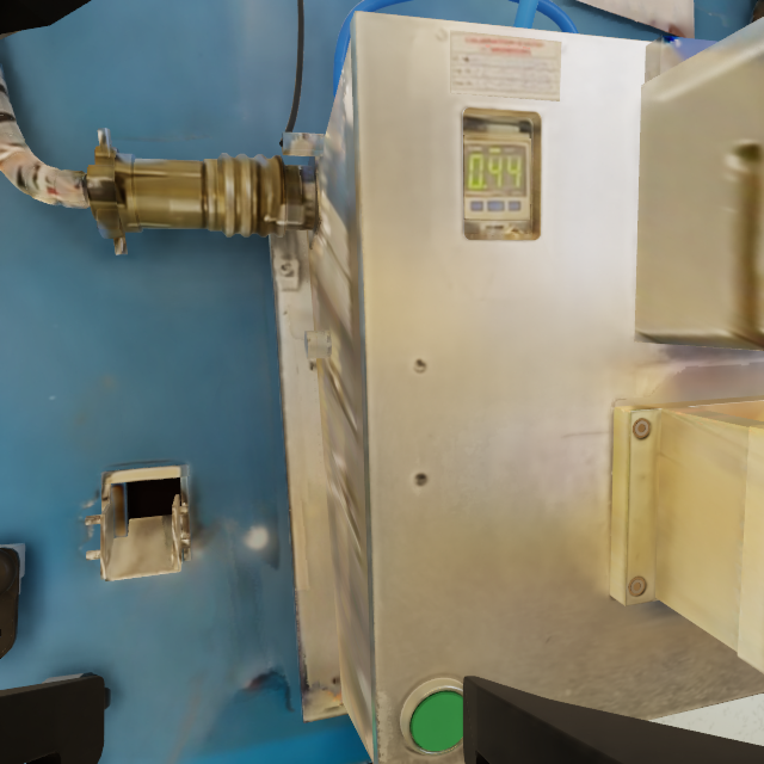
Of point (343, 618) and point (139, 167), which is nearer to your fingertips? Tell me briefly.
Point (343, 618) is nearer.
If I want the fingers aimed exactly at point (12, 172), how do I shift them without going forward, in cm? A rough figure will do. Tell me briefly.
16 centimeters to the left and 16 centimeters up.
how far till the fingertips are even with point (12, 172)
Answer in cm. A rough figure will do. Tell me briefly.
About 17 centimeters, forward only.
